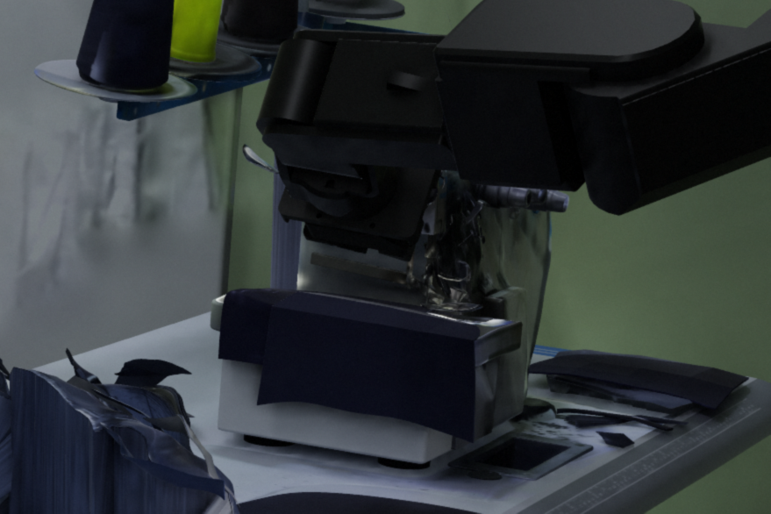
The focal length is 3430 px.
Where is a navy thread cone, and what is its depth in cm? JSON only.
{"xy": [118, 47], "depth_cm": 271.8}
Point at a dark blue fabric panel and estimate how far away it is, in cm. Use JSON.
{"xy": [356, 364], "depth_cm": 254.9}
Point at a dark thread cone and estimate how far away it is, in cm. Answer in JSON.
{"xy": [274, 15], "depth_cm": 297.0}
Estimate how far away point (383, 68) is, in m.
2.206
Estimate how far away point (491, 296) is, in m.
2.674
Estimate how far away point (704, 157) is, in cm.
208.9
